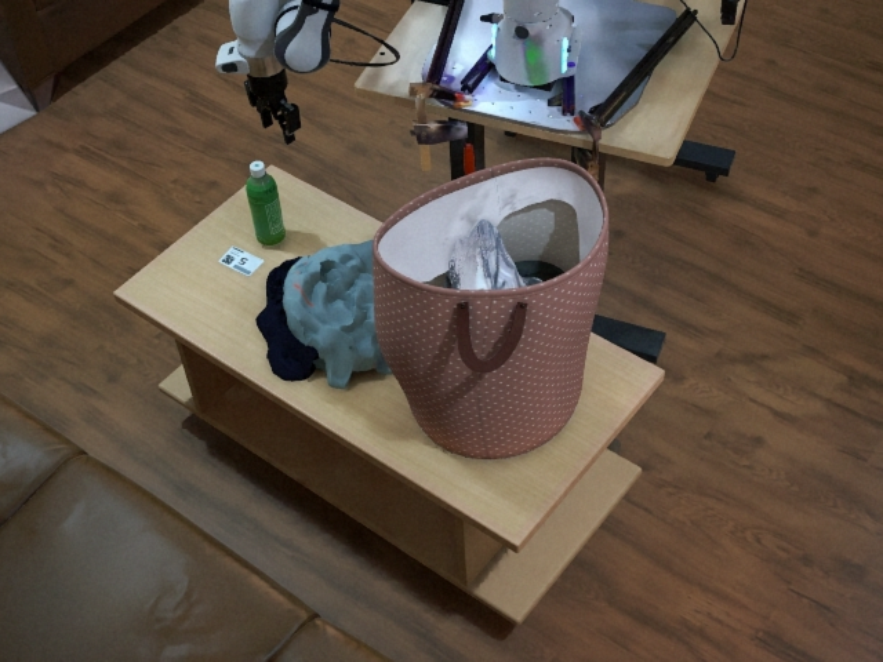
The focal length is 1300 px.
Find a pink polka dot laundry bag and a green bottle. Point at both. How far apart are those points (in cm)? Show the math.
Pink polka dot laundry bag: at (518, 341), depth ≈ 210.0 cm
Green bottle: at (269, 199), depth ≈ 271.5 cm
Offset in the image plane ≈ 56.2 cm
Depth offset = 271.5 − 210.0 = 61.5 cm
Total distance = √(offset in the image plane² + depth offset²) = √(56.2² + 61.5²) = 83.3 cm
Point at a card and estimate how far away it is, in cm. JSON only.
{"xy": [247, 264], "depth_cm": 278.2}
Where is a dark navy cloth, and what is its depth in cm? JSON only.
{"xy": [287, 363], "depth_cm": 256.7}
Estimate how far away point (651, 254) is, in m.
3.370
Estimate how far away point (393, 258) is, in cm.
225.1
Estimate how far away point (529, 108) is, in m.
2.626
